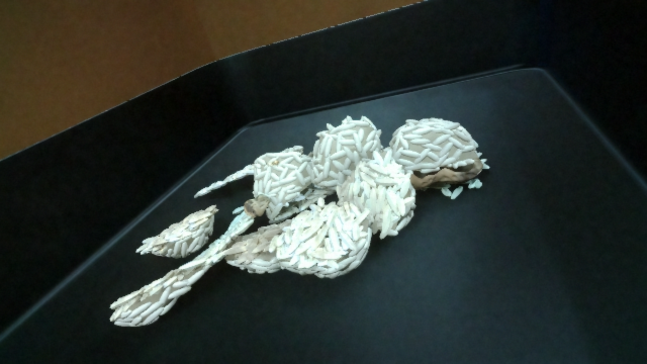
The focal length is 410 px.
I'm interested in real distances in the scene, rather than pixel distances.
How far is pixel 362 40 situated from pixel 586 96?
11.6 cm

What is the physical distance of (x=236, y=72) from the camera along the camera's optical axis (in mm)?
246

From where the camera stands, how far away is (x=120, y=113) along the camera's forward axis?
174mm

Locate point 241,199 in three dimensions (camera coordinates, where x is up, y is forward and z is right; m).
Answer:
(-0.007, 0.158, -0.031)

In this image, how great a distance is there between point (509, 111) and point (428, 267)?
0.10 meters

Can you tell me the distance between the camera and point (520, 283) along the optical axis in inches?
3.20

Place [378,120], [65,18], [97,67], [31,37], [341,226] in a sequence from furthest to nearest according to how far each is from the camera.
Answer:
[97,67]
[65,18]
[31,37]
[378,120]
[341,226]

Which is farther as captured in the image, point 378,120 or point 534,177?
point 378,120

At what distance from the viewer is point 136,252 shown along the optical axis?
139 millimetres

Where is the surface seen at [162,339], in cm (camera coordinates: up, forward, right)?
(-3.7, 9.7, -3.8)

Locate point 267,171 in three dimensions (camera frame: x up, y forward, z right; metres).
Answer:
(0.003, 0.132, -0.018)

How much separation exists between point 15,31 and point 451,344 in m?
0.37

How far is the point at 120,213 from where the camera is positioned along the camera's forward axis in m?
0.16

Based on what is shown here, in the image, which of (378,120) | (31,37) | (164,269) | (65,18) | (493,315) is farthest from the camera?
(65,18)

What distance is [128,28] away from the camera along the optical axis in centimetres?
42.1

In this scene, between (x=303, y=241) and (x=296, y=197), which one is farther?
(x=296, y=197)

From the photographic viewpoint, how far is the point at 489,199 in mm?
110

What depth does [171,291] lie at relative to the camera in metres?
0.10

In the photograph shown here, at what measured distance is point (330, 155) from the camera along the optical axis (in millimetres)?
122

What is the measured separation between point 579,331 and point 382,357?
0.03 metres

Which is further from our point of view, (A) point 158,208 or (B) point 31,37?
(B) point 31,37

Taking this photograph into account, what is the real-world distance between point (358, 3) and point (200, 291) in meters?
0.46

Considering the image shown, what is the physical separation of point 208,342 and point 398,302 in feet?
0.14
